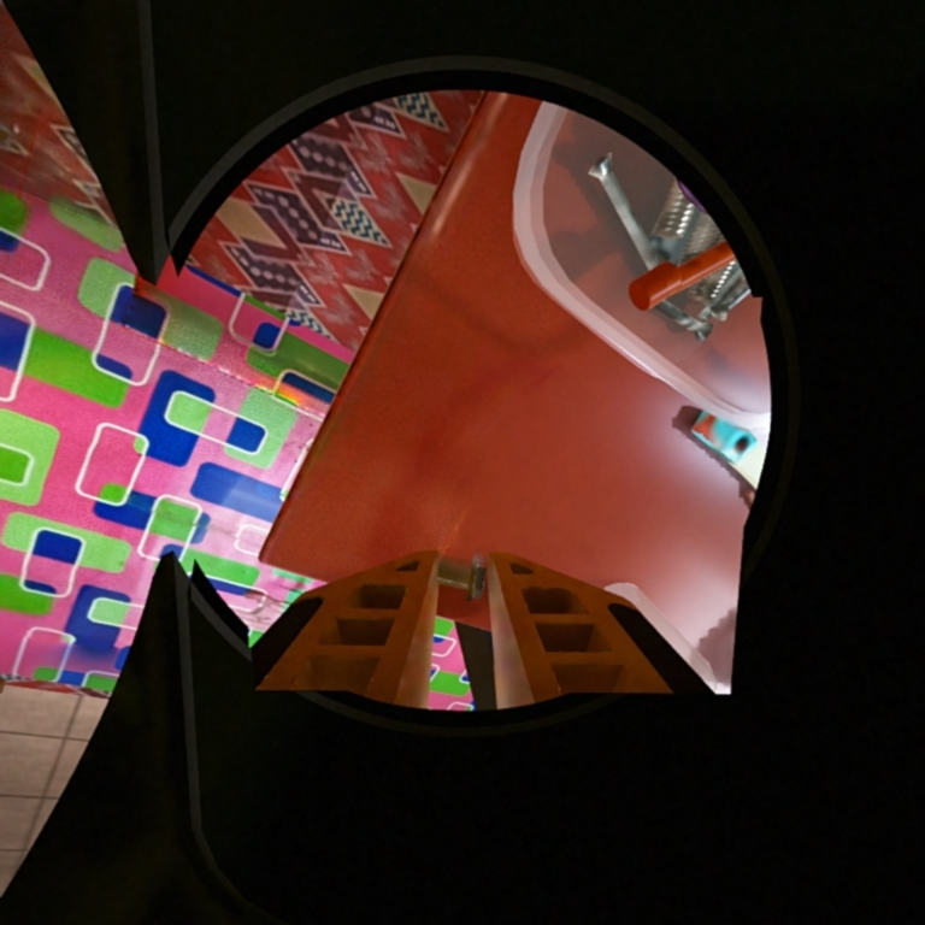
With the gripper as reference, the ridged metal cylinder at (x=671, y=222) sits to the right.
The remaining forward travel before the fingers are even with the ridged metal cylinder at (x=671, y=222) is 6.1 cm.
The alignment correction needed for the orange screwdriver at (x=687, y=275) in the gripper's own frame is 6.8 cm to the right and 6.9 cm up.
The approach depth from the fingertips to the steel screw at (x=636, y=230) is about 6.5 cm.
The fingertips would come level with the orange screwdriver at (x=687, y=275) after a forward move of 5.2 cm.
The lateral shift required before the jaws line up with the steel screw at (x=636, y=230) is 5.5 cm to the right.
